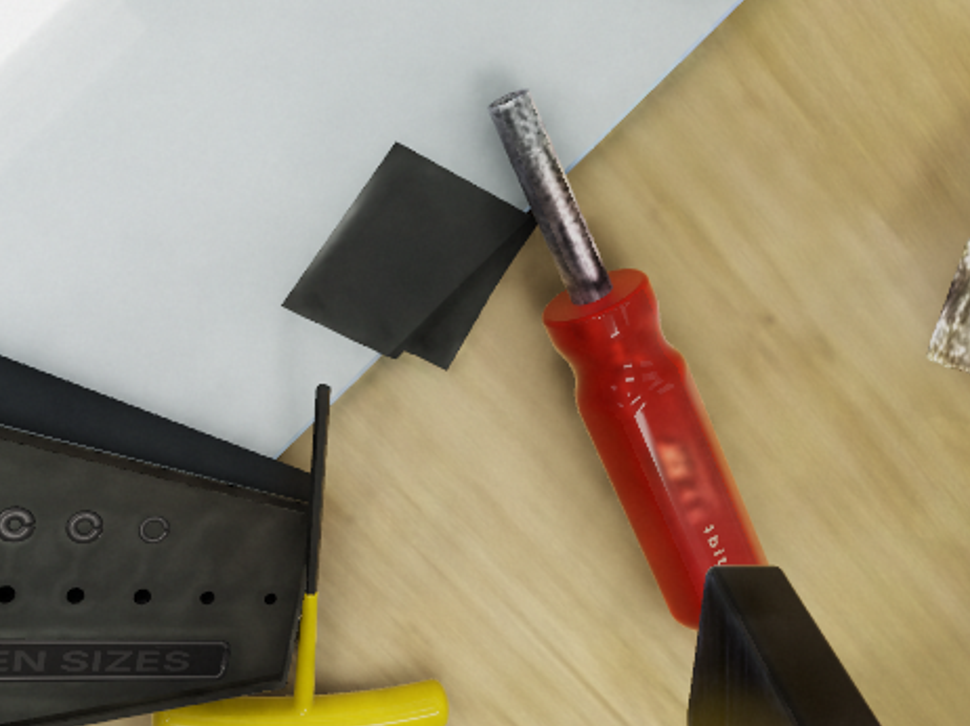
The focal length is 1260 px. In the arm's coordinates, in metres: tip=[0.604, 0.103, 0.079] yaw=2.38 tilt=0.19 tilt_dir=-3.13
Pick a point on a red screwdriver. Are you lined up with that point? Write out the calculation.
Red screwdriver: pixel (620, 311)
Spot straight below the gripper: (219, 275)
Error right in the picture ≈ 0.095 m
Error up in the picture ≈ -0.006 m
Picture right, in the arm's axes = (cos(yaw), sin(yaw)) = (cos(2.38), sin(2.38)) = (-0.724, 0.690)
Picture up, in the arm's axes = (-sin(yaw), cos(yaw)) = (-0.690, -0.724)
Move = error right × picture right + error up × picture up = 0.095 × (-0.724, 0.690) + (-0.006) × (-0.690, -0.724) = (-0.065, 0.070) m
Target = tip + move = (0.604, 0.103) + (-0.065, 0.070) = (0.539, 0.173) m
Distance to move = √((-0.065)² + 0.070²) = 0.096 m
Lined up (within 0.02 m)? 0.096 ≥ 0.02, so no
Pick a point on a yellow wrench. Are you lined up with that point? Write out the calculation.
Yellow wrench: pixel (362, 718)
Spot straight below the gripper: (219, 275)
Error right in the picture ≈ 0.035 m
Error up in the picture ≈ -0.121 m
Picture right, in the arm's axes = (cos(yaw), sin(yaw)) = (cos(2.38), sin(2.38)) = (-0.724, 0.690)
Picture up, in the arm's axes = (-sin(yaw), cos(yaw)) = (-0.690, -0.724)
Move = error right × picture right + error up × picture up = 0.035 × (-0.724, 0.690) + (-0.121) × (-0.690, -0.724) = (0.058, 0.112) m
Target = tip + move = (0.604, 0.103) + (0.058, 0.112) = (0.662, 0.215) m
Distance to move = √(0.058² + 0.112²) = 0.126 m
Lined up (within 0.02 m)? 0.126 ≥ 0.02, so no
